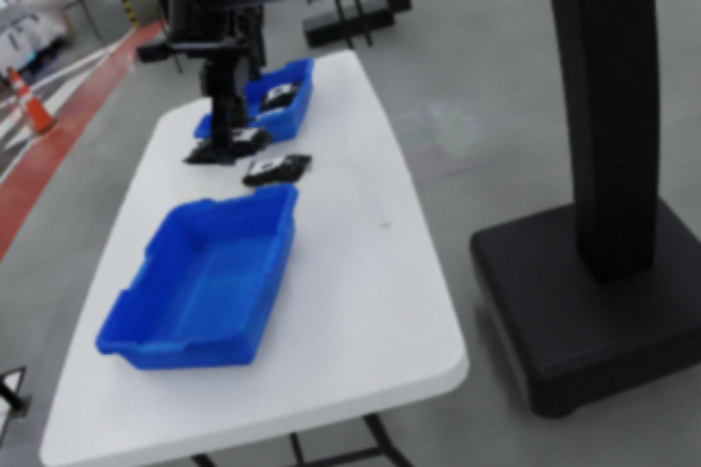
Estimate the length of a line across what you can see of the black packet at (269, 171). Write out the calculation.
Actual size ≈ 11.3 cm
Edge pixels: (245, 175), (304, 166)
Size in pixels = √((304 - 245)² + (175 - 166)²) = 60 px
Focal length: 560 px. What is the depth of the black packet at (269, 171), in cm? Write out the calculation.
Distance = focal length × actual size / size in pixels = 560 × 11.3 / 60 = 105.5 cm
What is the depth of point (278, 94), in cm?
126.6
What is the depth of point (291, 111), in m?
1.055
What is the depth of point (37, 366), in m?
2.114
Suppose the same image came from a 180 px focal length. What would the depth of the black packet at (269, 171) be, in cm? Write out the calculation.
Distance = focal length × actual size / size in pixels = 180 × 11.3 / 60 = 33.9 cm
